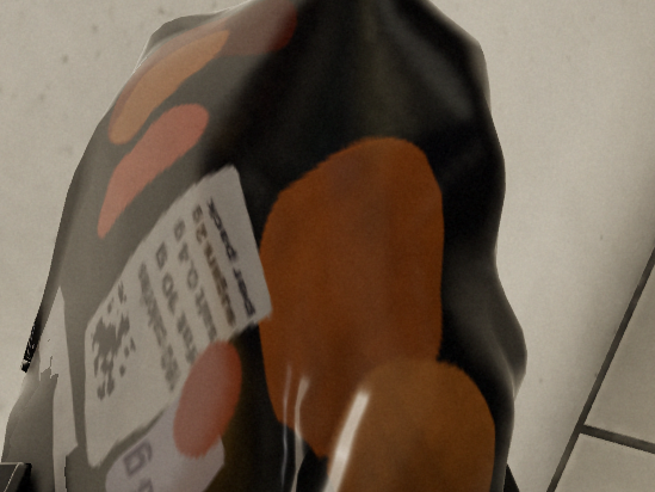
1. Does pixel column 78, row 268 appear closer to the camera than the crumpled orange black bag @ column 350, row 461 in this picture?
no
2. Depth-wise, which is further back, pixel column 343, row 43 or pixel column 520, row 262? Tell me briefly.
Pixel column 520, row 262 is further.
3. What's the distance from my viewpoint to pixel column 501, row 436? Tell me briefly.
Maybe 5.4 inches.
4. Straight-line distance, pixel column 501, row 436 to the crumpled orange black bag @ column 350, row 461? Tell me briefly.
Around 0.9 inches, point to point.
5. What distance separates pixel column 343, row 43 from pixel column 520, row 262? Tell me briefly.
I get 14.8 inches.
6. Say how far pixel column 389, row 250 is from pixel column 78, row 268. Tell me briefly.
It comes to 2.1 inches.
